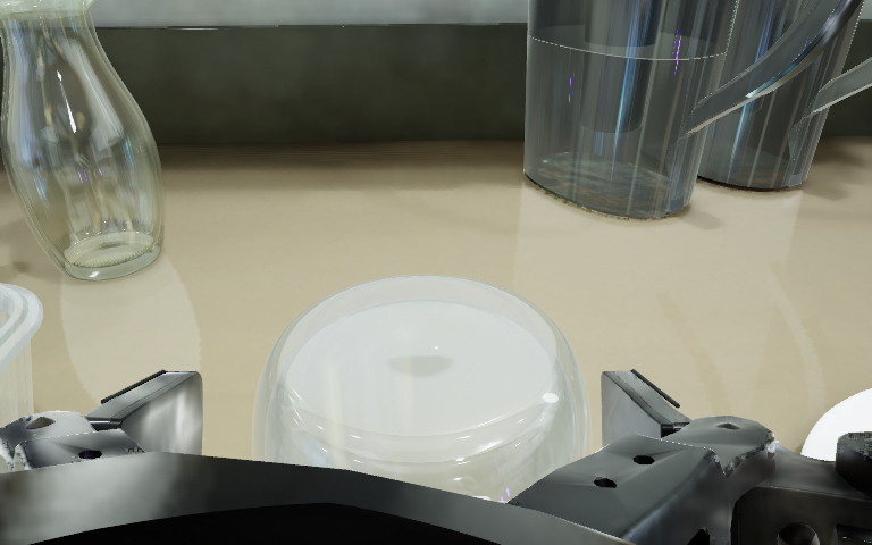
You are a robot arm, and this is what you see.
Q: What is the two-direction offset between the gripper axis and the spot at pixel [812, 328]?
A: Right 20.9 centimeters; down 2.0 centimeters.
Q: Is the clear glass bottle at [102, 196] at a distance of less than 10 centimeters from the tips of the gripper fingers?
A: No.
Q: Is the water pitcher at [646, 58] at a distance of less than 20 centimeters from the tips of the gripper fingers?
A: No.
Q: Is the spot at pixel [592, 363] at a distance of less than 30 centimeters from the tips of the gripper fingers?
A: Yes.
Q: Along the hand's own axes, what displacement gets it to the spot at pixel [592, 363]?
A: Right 8.5 centimeters; down 3.3 centimeters; forward 16.6 centimeters.
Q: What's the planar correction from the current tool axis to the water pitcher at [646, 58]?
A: Right 14.1 centimeters; up 13.8 centimeters.
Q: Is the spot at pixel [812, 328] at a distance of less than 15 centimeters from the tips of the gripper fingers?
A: No.
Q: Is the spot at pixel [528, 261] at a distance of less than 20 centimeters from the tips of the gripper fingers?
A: No.
